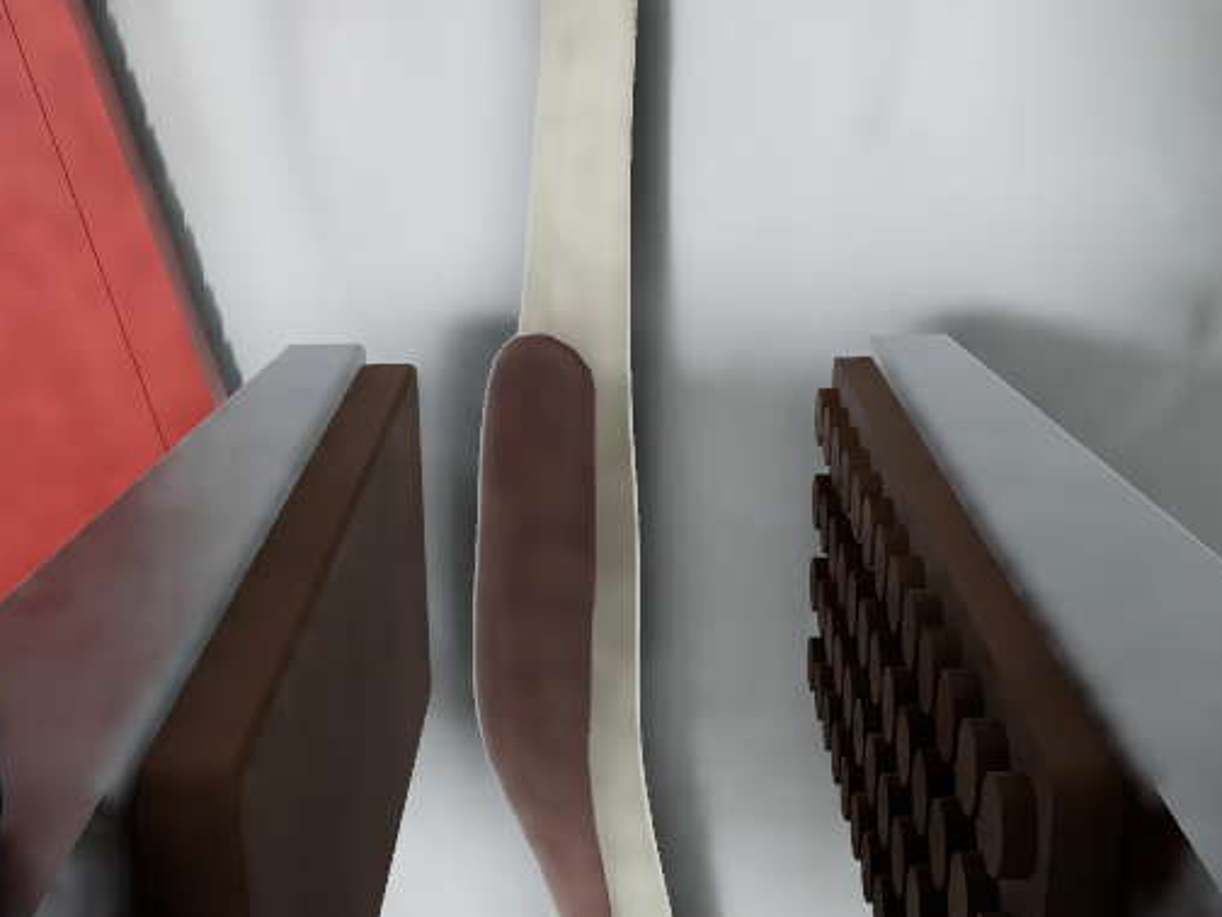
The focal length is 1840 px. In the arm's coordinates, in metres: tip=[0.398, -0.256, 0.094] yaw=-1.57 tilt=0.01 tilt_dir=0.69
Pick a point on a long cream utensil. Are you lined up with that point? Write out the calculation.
Long cream utensil: pixel (587, 753)
Going straight down, the gripper lands at: (616, 476)
Gap right in the picture ≈ -0.002 m
Gap up in the picture ≈ -0.018 m
Picture right, in the arm's axes = (cos(yaw), sin(yaw)) = (cos(-1.57), sin(-1.57)) = (0.001, -1.000)
Picture up, in the arm's axes = (-sin(yaw), cos(yaw)) = (1.000, 0.001)
Move = gap right · picture right + gap up · picture up = -0.002 · (0.001, -1.000) + (-0.018) · (1.000, 0.001) = (-0.018, 0.002) m
Goal = tip + move = (0.398, -0.256) + (-0.018, 0.002) = (0.380, -0.254) m
Distance to move = √((-0.018)² + 0.002²) = 0.018 m
Lined up (within 0.02 m)? 0.018 < 0.02, so yes
